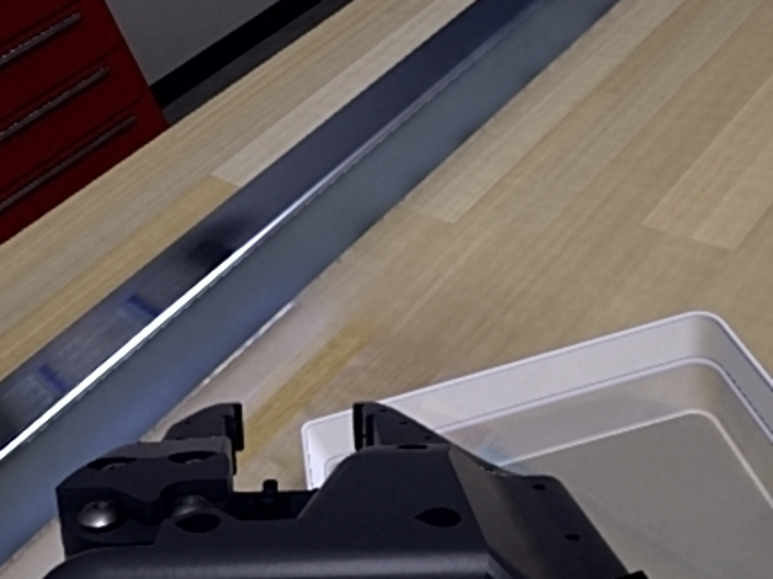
Sideways and up-down adjustment to point the claw at point (29,572)? Answer in a sentence.
=> Pointing the fingers straight at point (29,572) calls for a shift of 12.8 cm to the left and 12.7 cm down.
How far ahead of the fingertips, along the gripper's axis, is point (29,572)? Answer in a sentence.
=> The forward offset of point (29,572) from the gripper's fingertips along the gripper's pointing direction is 12.5 cm.
In this image, how far are the gripper's fingertips from point (408,307)? Answer in a sentence.
=> The distance from the fingertips to point (408,307) is 20.5 cm.
Would a 9 cm advance of the TCP along its approach vector fall short of point (214,378)?
=> yes
In this wrist-cam shot, is point (214,378) on the left or the right side of the fingers? Answer in a sentence.
=> From the hand's current position, point (214,378) is to the left.
